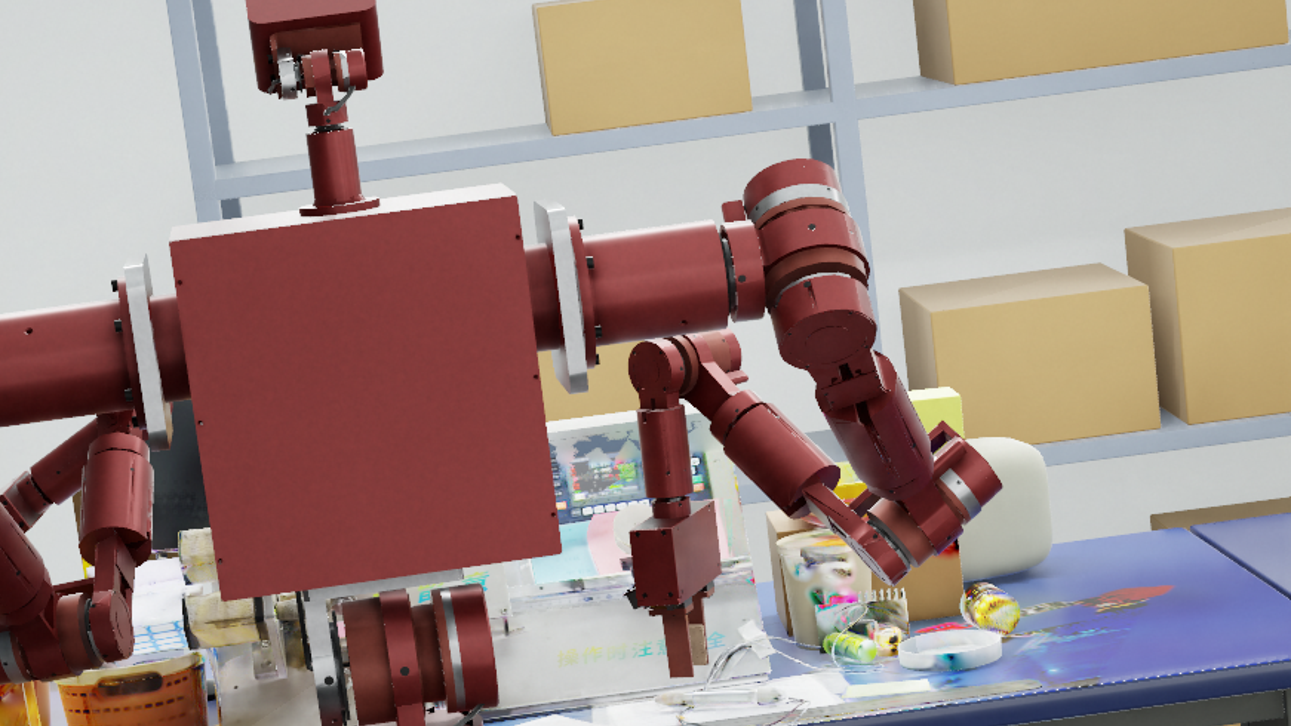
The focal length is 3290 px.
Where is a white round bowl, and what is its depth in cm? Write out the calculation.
Pixel: (980, 652)
Opposite edges: (898, 655), (1000, 645)
Size in the image = √((1000 − 898)² + (655 − 645)²) = 102 px
True size ≈ 10.1 cm
Depth = focal length × true size / size in the image = 3290 × 10.1 / 102 = 325.8 cm
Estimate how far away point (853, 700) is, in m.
3.174
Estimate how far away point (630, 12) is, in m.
4.833
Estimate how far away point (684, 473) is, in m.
3.121
